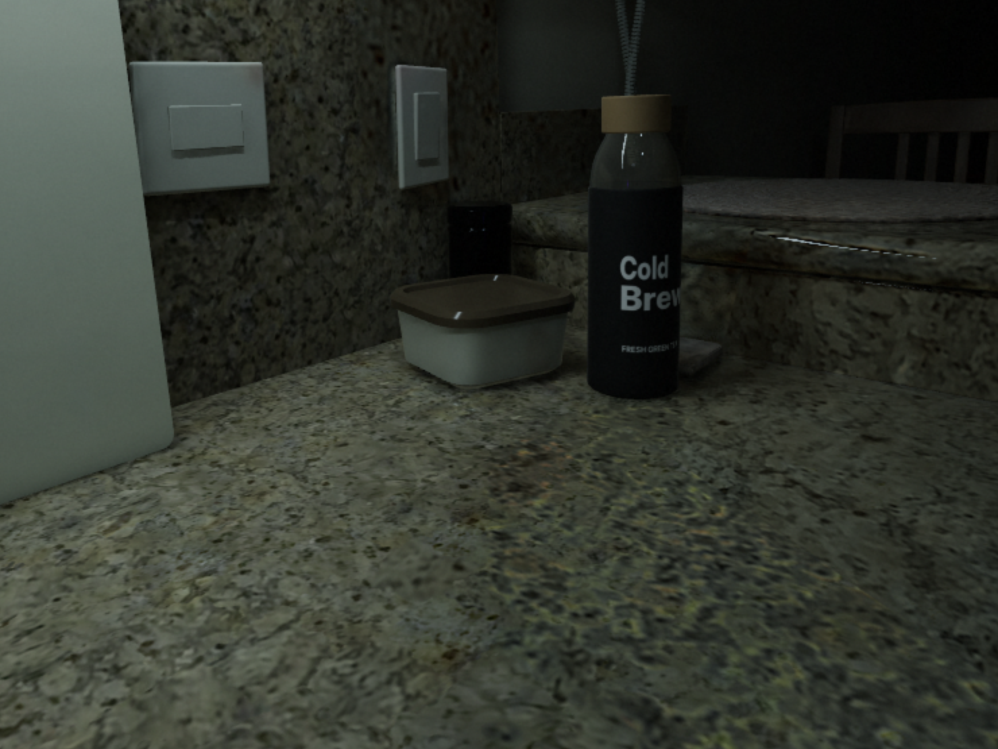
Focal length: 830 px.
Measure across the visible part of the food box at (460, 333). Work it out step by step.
Physical span: about 14.3 cm
Opposite edges: (403, 342), (567, 318)
Apparent span = sqrt((567 - 403)^2 + (342 - 318)^2) = 166 px
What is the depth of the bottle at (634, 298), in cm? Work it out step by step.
Physical span: about 20.1 cm
Opposite edges: (633, 399), (636, 133)
Apparent span = sqrt((636 - 633)^2 + (399 - 133)^2) = 266 px
Distance = focal length * physical span / apparent span = 830 * 20.1 / 266 = 62.7 cm
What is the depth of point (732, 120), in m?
1.388
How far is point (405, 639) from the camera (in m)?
0.359
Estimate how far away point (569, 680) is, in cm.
32.9
